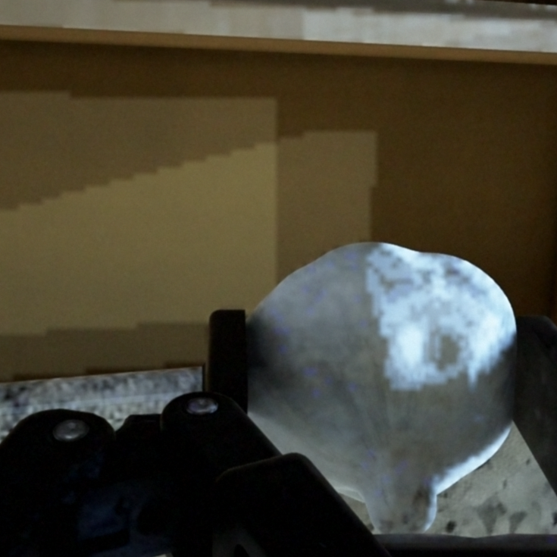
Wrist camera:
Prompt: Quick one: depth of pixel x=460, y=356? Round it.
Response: Approximately 15 centimeters

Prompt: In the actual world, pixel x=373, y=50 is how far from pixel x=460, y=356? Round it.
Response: Approximately 21 centimeters

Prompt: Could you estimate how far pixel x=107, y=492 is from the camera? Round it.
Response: Approximately 11 centimeters

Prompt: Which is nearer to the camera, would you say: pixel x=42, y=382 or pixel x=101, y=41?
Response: Pixel x=42, y=382

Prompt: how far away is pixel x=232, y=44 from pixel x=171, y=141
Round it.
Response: Approximately 7 centimeters

